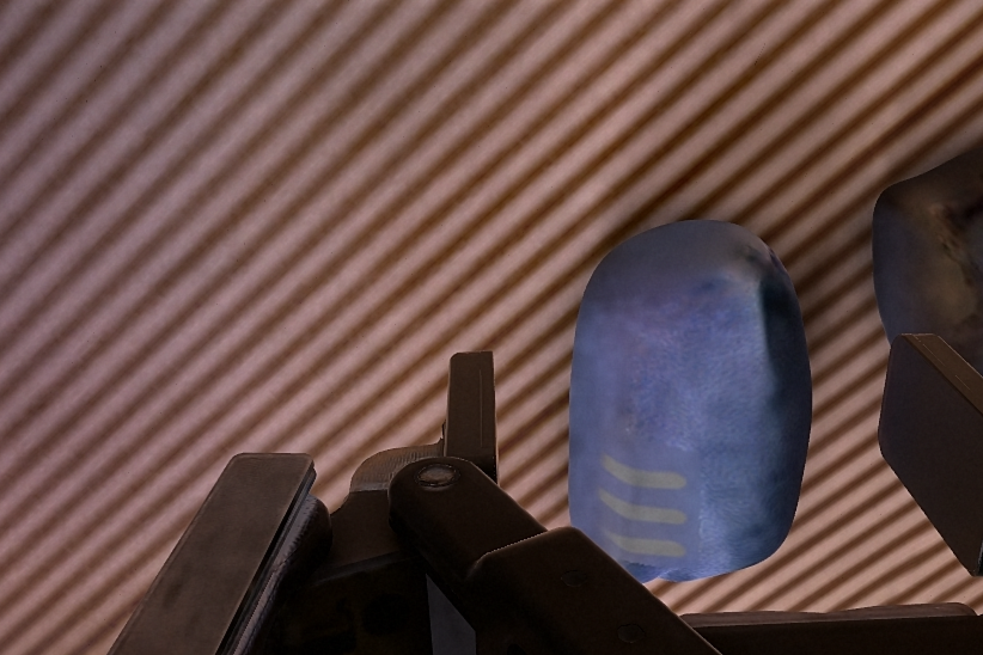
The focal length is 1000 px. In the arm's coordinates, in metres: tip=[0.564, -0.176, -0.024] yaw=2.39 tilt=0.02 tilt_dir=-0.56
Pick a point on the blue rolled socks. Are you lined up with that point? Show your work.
Blue rolled socks: pixel (715, 485)
Going straight down, the gripper lands at: (650, 289)
Error right in the picture ≈ 0.015 m
Error up in the picture ≈ -0.044 m
Picture right, in the arm's axes = (cos(yaw), sin(yaw)) = (cos(2.39), sin(2.39)) = (-0.731, 0.683)
Picture up, in the arm's axes = (-sin(yaw), cos(yaw)) = (-0.683, -0.731)
Move = error right × picture right + error up × picture up = 0.015 × (-0.731, 0.683) + (-0.044) × (-0.683, -0.731) = (0.019, 0.042) m
Goal = tip + move = (0.564, -0.176) + (0.019, 0.042) = (0.583, -0.134) m
Distance to move = √(0.019² + 0.042²) = 0.046 m
Lined up (within 0.02 m)? 0.046 ≥ 0.02, so no
